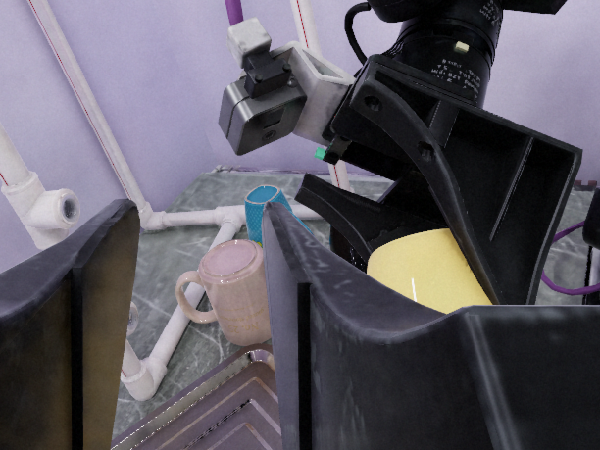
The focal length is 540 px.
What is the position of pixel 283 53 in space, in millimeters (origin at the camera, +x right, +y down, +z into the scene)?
(-9, -92, 291)

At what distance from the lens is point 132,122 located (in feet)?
3.124

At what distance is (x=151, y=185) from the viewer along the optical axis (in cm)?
101.1

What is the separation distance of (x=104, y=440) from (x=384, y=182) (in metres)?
0.869

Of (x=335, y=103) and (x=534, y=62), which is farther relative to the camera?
(x=534, y=62)

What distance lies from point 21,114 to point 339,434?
81.8 cm

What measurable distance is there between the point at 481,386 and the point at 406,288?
0.216 m

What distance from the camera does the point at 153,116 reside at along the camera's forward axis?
998mm

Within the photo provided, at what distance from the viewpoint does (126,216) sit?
13.0cm

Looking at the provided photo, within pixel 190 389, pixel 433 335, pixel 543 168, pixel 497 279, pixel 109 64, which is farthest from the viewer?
pixel 109 64

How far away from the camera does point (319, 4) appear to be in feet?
2.853

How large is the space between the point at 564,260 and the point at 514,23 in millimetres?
336

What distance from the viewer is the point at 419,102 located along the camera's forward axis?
0.246m

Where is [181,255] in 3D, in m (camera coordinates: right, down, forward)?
(-0.202, 0.051, 0.907)

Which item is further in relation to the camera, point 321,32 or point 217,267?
point 321,32

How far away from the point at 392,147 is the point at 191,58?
0.825 meters

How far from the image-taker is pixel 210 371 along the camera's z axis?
2.192ft

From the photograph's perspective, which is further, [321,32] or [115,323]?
[321,32]

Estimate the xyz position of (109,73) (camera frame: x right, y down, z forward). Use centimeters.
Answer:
(-32.6, -26.0, 89.3)

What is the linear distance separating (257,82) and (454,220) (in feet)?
0.381

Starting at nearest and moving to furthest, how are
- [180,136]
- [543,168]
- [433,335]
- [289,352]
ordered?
1. [433,335]
2. [289,352]
3. [543,168]
4. [180,136]

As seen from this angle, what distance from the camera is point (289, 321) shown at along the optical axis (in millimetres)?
103

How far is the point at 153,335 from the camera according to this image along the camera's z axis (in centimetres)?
76.0
